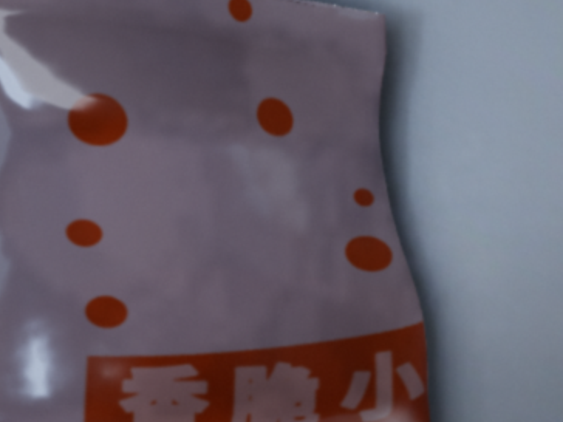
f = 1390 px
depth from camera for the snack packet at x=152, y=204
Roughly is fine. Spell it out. sixteen centimetres
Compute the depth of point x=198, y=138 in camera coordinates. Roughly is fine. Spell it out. fifteen centimetres
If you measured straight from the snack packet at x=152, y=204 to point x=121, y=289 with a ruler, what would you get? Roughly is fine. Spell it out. one centimetre
